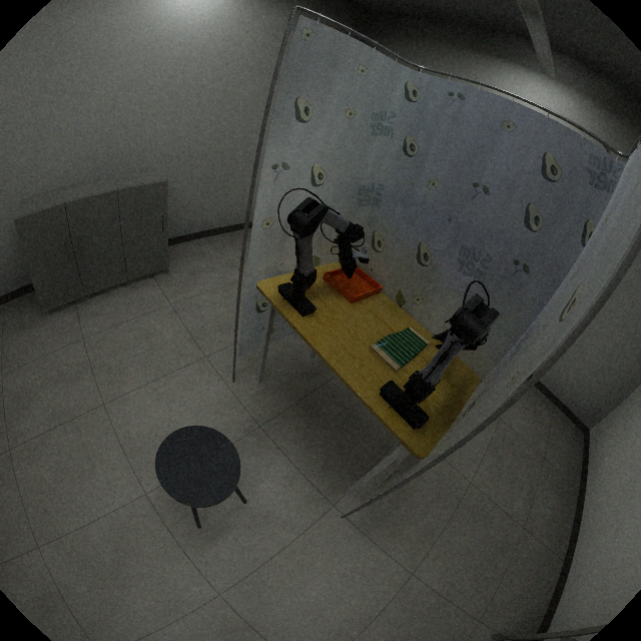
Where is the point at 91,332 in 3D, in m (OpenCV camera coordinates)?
(-1.645, 0.083, 1.616)

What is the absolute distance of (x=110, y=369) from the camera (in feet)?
4.857

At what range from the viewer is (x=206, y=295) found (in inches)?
87.08

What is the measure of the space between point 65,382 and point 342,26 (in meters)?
2.290

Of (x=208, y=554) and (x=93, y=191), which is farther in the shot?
(x=93, y=191)

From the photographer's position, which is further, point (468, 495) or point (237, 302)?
point (468, 495)

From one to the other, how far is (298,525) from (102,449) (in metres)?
1.105

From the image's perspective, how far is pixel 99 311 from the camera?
1.764 meters

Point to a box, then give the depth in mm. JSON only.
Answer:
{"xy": [355, 285], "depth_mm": 1449}

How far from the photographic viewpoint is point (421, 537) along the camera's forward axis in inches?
47.54

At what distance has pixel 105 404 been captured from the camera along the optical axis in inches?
51.54

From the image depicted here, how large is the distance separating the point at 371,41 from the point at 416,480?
219.3cm

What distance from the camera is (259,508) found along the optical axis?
1188 mm

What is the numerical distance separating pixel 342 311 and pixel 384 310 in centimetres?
22.8

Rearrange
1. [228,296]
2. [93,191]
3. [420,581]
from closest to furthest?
1. [420,581]
2. [93,191]
3. [228,296]

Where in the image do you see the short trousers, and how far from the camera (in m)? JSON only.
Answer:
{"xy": [410, 344], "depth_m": 1.211}

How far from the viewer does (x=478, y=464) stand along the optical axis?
1.633 metres

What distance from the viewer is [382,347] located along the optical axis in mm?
1151

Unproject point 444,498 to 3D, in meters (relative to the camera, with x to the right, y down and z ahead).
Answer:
(0.753, 1.082, 1.412)
